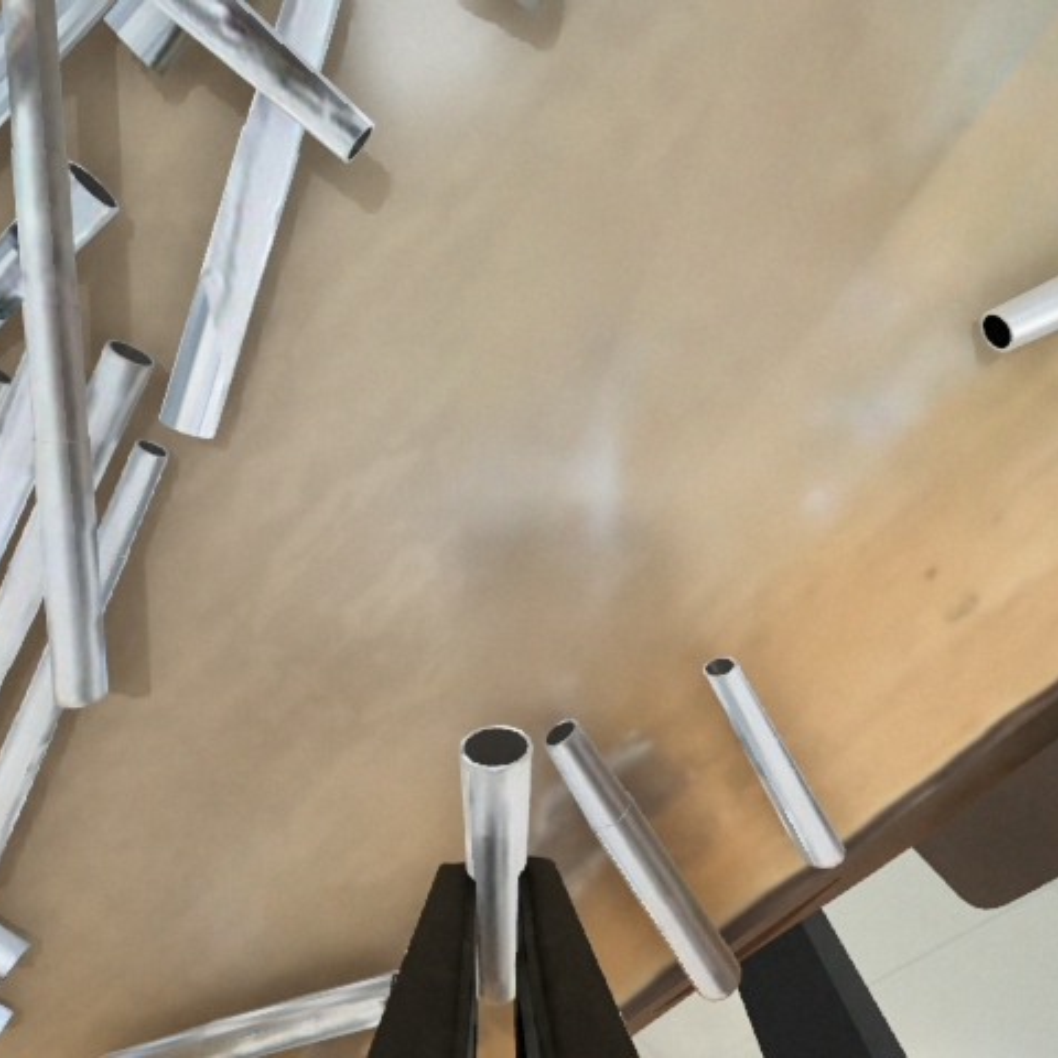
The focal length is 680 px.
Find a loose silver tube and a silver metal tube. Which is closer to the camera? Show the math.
Loose silver tube: pixel (578, 763), depth ≈ 11.2 cm
Silver metal tube: pixel (272, 71), depth ≈ 8.1 cm
Comparison: 8.1 < 11.2
Closer: silver metal tube
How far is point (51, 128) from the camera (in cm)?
8.4
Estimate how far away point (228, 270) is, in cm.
9.3
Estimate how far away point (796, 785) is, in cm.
11.1
